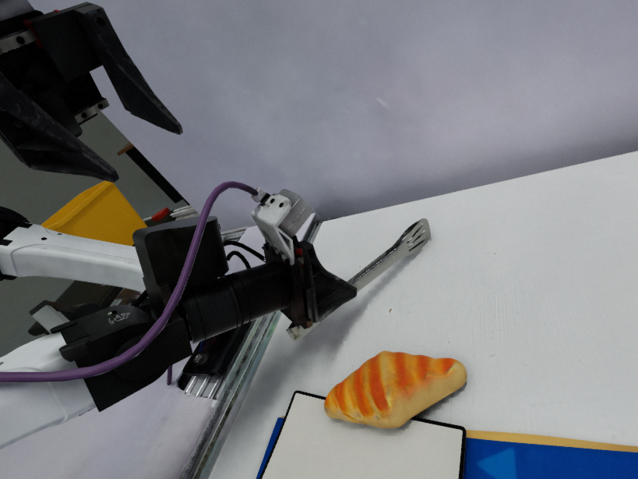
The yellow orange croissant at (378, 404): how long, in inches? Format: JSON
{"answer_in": 4.9}
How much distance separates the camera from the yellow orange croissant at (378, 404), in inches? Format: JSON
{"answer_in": 12.9}
